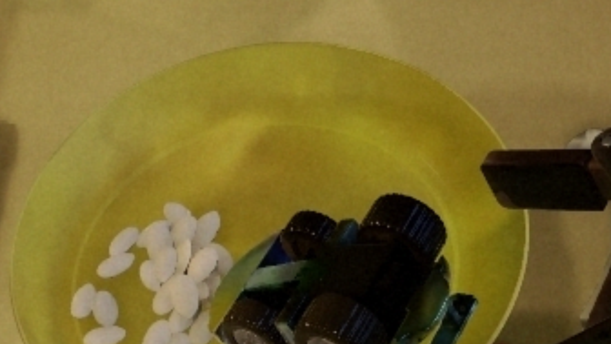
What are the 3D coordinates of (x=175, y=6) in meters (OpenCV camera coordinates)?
(-0.058, -0.073, 0.592)

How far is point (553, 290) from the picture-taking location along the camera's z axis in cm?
47.7

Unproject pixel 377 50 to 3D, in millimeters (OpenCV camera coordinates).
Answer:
(30, -51, 562)

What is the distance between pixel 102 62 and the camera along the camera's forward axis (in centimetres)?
57.5

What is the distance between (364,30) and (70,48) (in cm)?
12.9

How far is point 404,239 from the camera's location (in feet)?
1.409

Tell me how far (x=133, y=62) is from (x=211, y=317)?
0.154m

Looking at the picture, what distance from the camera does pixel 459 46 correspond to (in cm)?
55.8

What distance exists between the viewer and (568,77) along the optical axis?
541mm

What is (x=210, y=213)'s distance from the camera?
50.8 cm

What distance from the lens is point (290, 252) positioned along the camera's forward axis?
47.2 centimetres

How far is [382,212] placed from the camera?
434mm

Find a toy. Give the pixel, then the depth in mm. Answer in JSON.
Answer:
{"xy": [360, 313], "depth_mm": 409}
